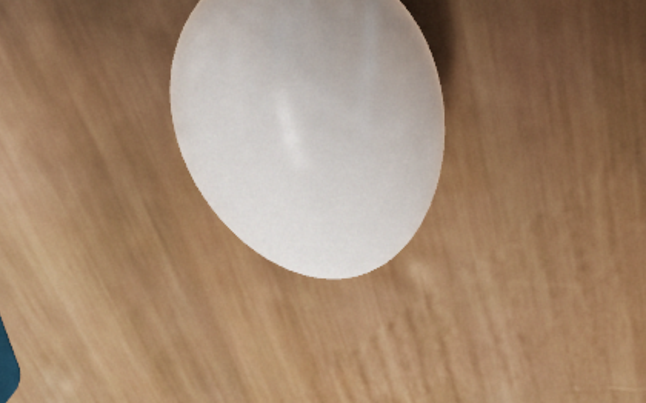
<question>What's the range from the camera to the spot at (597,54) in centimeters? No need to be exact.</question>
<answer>~21 cm</answer>
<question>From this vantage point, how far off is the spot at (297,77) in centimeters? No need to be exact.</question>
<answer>~16 cm</answer>
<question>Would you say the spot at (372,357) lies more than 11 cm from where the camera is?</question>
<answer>Yes</answer>
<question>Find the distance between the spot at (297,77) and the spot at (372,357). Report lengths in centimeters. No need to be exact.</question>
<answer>~11 cm</answer>
